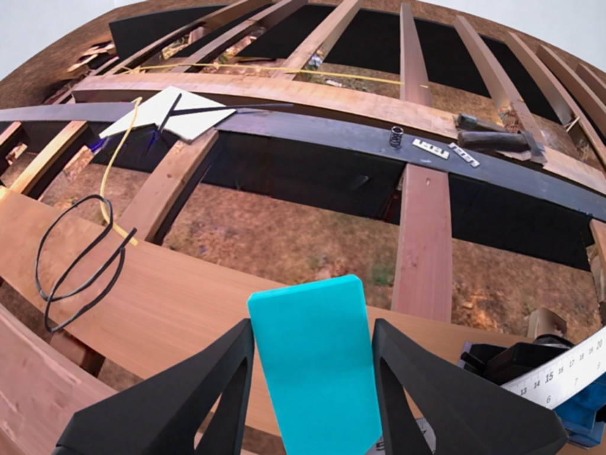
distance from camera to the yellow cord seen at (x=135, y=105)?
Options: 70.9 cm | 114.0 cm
70.9 cm
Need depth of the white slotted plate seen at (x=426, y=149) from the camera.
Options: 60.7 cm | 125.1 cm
60.7 cm
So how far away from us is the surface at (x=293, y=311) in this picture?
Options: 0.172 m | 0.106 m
0.106 m
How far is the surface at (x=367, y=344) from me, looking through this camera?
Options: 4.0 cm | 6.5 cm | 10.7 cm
10.7 cm
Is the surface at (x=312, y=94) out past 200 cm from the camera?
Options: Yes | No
No
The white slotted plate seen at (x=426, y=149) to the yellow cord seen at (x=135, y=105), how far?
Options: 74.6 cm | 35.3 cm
74.6 cm
